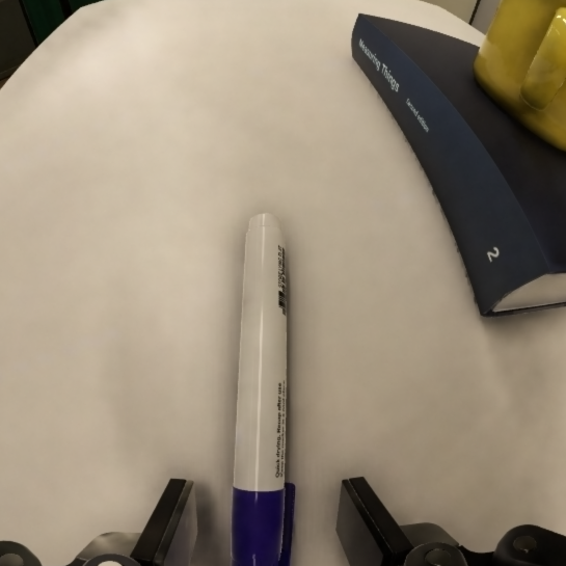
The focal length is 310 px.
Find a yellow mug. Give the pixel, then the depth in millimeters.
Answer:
[554,107], 102 millimeters

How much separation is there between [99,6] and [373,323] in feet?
2.140

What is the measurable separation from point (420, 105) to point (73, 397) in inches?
8.27

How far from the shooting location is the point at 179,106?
167 mm

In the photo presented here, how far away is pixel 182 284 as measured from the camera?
0.115 m

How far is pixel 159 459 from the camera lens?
8.6 cm

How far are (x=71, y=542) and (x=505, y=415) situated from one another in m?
0.176

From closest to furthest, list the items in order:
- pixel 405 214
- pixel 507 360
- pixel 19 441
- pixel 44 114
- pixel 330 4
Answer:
pixel 19 441, pixel 507 360, pixel 405 214, pixel 44 114, pixel 330 4

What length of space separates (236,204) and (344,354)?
78mm

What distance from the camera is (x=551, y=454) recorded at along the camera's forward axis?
0.094 meters

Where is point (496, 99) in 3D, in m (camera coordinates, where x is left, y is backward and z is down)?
(-0.124, -0.128, -0.102)

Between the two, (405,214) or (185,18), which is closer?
(405,214)

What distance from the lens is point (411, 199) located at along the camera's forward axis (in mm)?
146

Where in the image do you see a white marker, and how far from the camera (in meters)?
[259,373], 0.088 meters

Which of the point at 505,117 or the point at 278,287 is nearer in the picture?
the point at 278,287

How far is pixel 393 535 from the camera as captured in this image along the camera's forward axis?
0.050 meters

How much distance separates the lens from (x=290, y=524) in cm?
7.6

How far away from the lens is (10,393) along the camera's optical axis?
0.086 metres

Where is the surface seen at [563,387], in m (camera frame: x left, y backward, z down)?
(-0.144, -0.109, 0.051)
